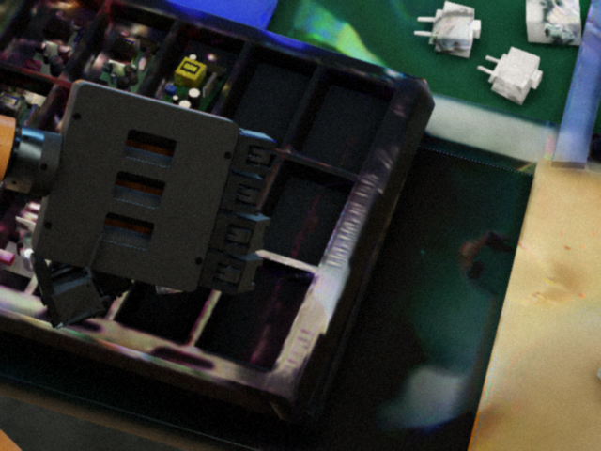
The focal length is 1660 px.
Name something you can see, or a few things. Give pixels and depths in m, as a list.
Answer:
- white housing [444, 35]: 1.580 m

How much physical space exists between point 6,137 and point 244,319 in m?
0.299

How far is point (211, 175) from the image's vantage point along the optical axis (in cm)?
116.6

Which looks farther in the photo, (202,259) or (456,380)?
(456,380)

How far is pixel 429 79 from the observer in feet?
5.192

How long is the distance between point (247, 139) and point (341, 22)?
47.9 cm

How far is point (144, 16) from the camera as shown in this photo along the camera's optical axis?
151.4cm

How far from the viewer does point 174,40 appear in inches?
58.76

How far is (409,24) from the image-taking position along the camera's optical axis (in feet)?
5.327

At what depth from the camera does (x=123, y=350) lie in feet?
4.247

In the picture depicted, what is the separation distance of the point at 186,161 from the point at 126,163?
0.042 m

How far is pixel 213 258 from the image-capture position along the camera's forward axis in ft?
3.855

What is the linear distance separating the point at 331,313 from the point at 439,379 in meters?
0.114

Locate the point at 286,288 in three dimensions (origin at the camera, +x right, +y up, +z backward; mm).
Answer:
(-11, -52, -1359)

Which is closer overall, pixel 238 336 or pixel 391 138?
pixel 238 336

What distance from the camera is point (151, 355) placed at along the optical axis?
50.76 inches

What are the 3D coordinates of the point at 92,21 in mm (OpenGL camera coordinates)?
(-191, 187, -1522)

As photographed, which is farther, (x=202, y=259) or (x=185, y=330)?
(x=185, y=330)
